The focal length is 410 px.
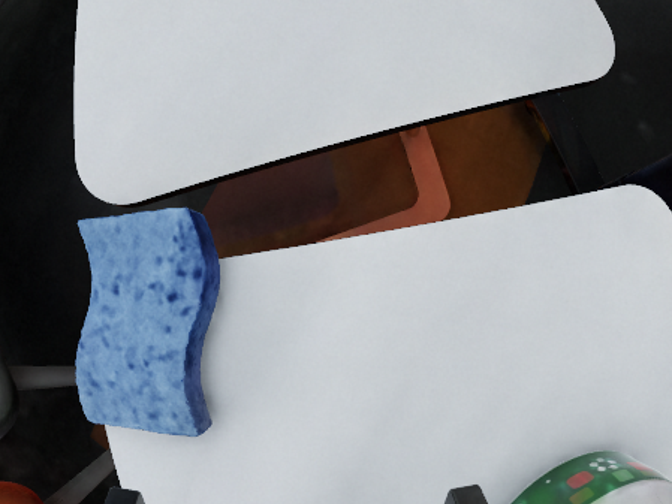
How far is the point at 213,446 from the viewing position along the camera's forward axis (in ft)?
0.642

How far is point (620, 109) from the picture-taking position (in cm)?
83.6

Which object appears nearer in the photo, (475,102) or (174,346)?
(174,346)

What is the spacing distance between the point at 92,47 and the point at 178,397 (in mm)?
226

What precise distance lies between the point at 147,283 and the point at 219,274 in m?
0.036

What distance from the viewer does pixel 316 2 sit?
21.3 centimetres

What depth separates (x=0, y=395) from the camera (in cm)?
42.0

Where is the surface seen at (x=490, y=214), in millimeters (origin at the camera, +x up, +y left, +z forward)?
(18, -79, 201)

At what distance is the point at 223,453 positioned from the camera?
195mm

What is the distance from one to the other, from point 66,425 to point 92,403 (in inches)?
35.91

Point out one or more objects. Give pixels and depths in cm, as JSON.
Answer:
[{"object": "blue sponge", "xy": [157, 368], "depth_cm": 17.8}]

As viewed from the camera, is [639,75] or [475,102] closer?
[475,102]

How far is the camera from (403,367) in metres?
0.196

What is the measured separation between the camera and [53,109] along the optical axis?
885mm

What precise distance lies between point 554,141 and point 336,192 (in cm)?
46.1

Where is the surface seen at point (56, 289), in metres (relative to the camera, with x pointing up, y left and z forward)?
(-0.107, 0.676, 0.845)

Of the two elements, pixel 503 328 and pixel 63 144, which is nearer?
pixel 503 328

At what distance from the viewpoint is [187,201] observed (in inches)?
33.50
